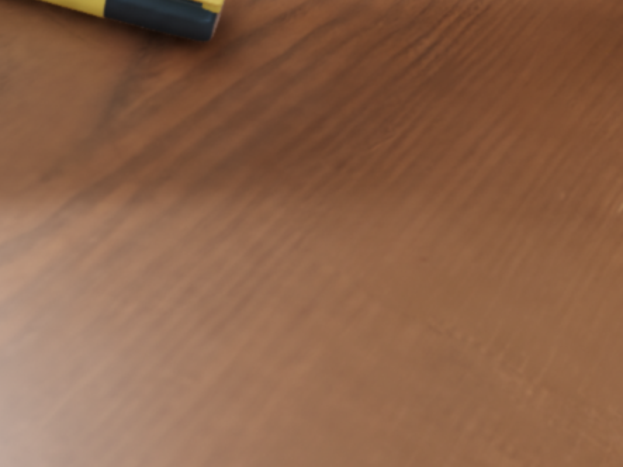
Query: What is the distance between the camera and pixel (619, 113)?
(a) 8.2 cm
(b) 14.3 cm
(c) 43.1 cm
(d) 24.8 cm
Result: (c) 43.1 cm
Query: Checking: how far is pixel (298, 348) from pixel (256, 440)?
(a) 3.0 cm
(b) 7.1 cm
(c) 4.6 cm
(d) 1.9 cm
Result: (a) 3.0 cm
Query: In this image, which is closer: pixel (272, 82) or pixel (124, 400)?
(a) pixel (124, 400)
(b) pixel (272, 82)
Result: (a) pixel (124, 400)
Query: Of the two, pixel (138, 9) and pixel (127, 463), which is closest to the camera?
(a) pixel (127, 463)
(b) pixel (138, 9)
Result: (a) pixel (127, 463)
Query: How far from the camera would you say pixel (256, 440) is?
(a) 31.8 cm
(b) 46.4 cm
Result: (a) 31.8 cm
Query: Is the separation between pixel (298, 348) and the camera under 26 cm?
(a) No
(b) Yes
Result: (a) No
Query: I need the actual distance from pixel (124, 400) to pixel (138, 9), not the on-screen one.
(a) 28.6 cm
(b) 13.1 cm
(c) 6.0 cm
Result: (b) 13.1 cm
